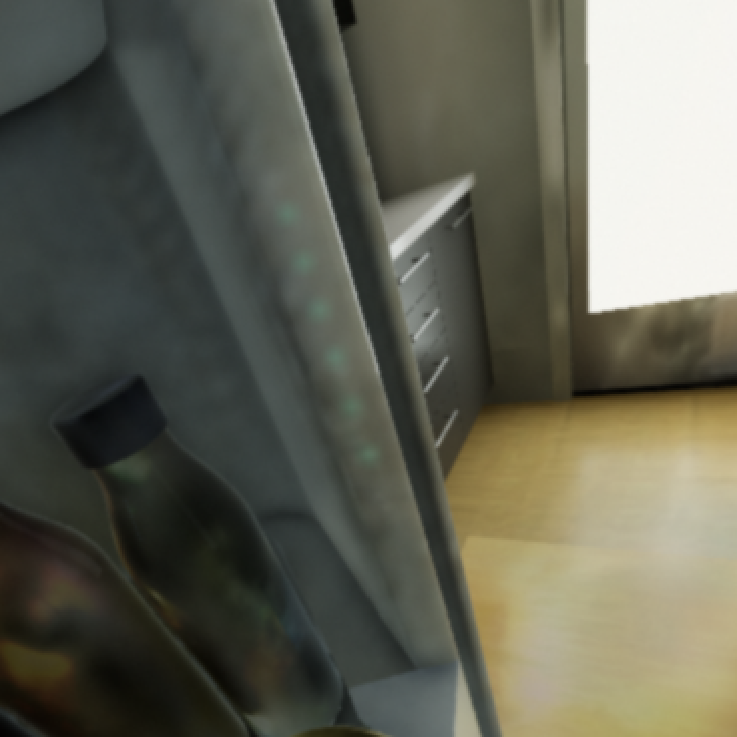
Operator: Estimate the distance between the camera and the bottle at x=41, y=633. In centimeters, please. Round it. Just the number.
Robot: 13
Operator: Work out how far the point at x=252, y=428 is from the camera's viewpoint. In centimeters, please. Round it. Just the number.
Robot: 21
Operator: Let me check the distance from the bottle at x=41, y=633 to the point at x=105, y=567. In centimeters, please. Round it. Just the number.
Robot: 3
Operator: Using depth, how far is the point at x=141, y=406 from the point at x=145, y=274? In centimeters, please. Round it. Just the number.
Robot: 6
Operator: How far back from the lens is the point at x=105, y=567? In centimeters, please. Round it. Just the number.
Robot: 16
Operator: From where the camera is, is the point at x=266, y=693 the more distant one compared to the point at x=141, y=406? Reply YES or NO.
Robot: YES
